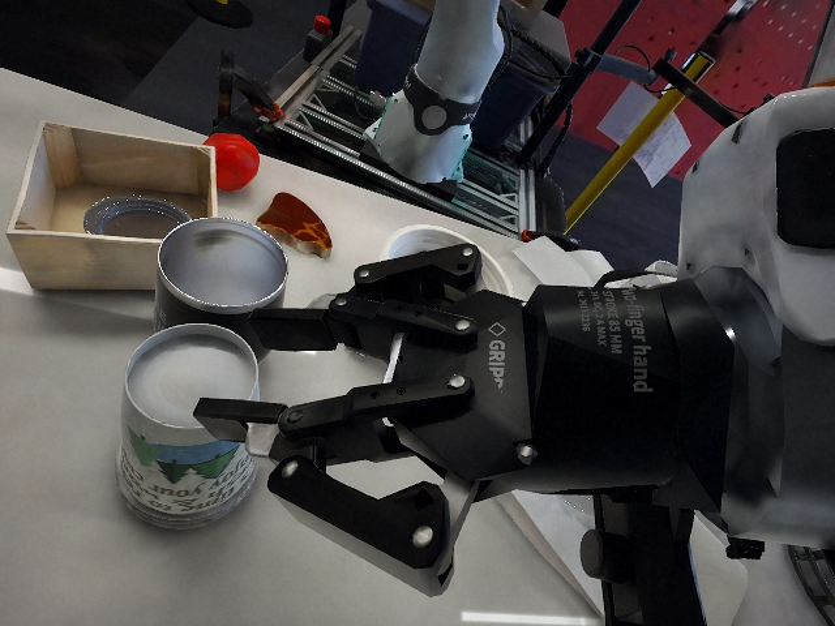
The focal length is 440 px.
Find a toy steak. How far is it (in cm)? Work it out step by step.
Pixel: (286, 230)
Edge pixels: (268, 206), (331, 249)
Span in pixels = √((331 - 268)² + (249 - 206)²) = 76 px
Real span ≈ 8.3 cm
Distance = focal length × real span / span in pixels = 440 × 8.3 / 76 = 48.1 cm
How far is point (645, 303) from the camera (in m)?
0.134
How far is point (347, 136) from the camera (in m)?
0.762
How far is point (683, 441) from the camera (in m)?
0.118
